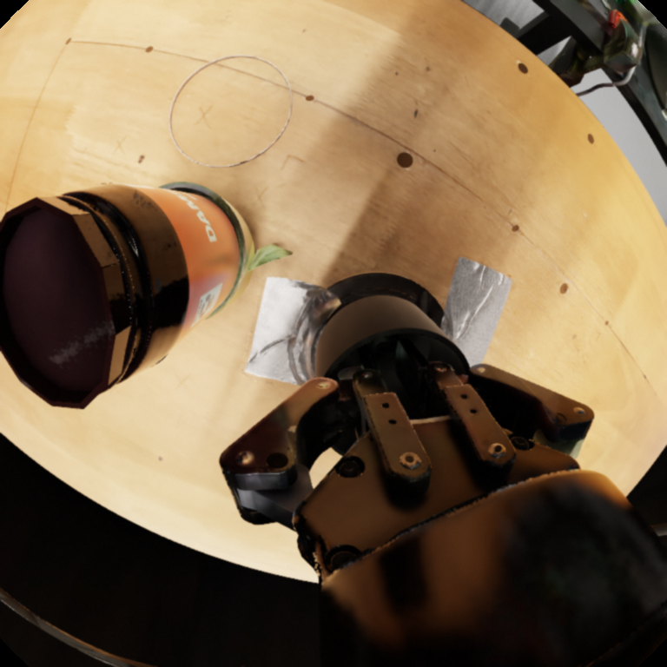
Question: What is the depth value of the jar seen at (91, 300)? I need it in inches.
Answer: Close to 2.5 in.

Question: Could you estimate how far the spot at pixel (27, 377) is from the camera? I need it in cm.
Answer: I'd say 6.5 cm.

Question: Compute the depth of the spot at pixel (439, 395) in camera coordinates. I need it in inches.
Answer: I'd estimate 4.3 in.

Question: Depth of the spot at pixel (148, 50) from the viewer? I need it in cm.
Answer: 12.3 cm or so.

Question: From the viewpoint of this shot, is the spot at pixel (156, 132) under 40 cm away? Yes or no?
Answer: yes

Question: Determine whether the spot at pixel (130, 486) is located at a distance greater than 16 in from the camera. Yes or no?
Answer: no

